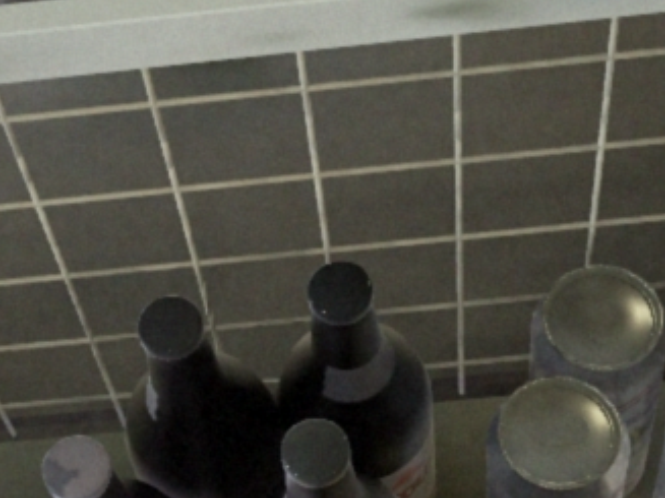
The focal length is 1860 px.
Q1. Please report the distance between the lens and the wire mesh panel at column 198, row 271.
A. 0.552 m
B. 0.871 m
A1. B

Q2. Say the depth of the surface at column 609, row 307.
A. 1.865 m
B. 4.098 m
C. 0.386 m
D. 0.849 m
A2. D

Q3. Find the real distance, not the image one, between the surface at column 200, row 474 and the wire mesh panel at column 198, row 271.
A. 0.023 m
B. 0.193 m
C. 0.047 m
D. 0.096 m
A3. D

